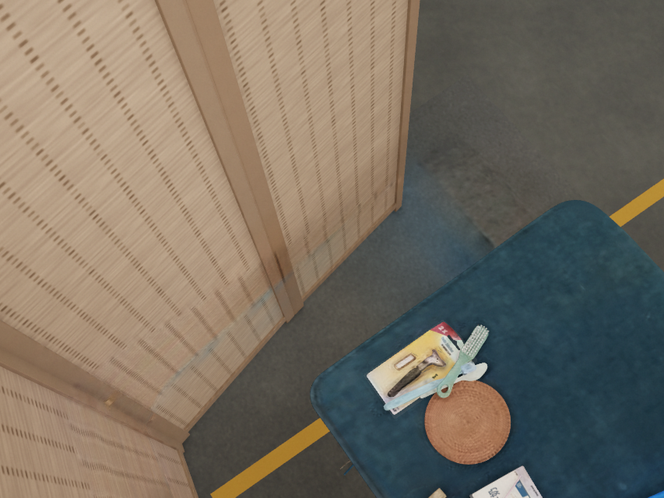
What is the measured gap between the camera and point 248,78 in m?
1.23

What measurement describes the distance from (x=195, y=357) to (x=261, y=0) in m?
1.02

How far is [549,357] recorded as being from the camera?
4.854 feet

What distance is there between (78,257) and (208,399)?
1.08m

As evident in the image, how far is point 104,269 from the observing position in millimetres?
1274

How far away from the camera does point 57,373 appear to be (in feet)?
4.47

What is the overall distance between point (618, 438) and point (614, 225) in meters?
0.42

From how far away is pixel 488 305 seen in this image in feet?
4.99

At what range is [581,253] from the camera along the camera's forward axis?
1.55 meters

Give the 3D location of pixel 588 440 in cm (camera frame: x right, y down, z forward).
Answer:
(47.2, 35.1, 142.3)

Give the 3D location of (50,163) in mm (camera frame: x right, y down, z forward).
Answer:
(-358, -109, 991)

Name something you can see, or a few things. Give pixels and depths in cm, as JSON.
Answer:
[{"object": "brown woven coaster", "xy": [478, 420], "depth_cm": 144.0}, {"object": "green brush", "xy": [466, 356], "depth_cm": 147.3}]

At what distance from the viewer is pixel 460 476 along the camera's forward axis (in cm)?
141.1

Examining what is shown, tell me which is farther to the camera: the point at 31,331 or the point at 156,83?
the point at 31,331

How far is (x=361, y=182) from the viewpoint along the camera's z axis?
2.01 metres

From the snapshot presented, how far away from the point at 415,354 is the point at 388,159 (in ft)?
2.37

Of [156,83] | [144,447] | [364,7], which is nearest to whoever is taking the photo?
[156,83]

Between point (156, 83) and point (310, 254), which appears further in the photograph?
point (310, 254)
